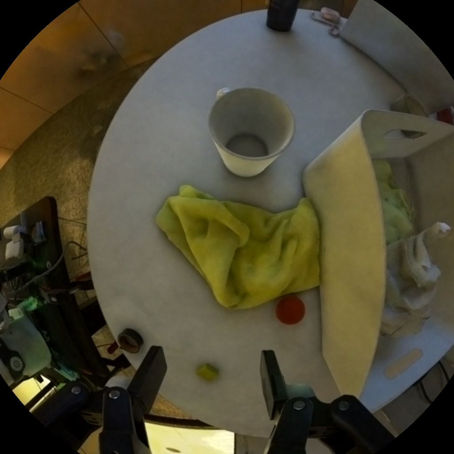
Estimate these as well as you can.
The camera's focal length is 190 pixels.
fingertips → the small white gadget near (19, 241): 44.6 centimetres.
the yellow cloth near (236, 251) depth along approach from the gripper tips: 14.1 centimetres.
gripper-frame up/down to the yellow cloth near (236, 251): Up by 3.8 centimetres.
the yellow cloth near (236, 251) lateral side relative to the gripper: Right.
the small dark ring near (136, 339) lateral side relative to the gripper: Left.
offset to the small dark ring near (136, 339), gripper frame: Left by 15.3 centimetres / down by 13.6 centimetres / forward by 16.3 centimetres.
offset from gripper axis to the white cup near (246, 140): Right by 3.7 centimetres / up by 19.2 centimetres.
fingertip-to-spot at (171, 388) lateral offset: Left by 11.3 centimetres.
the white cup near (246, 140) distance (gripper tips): 25.9 centimetres.
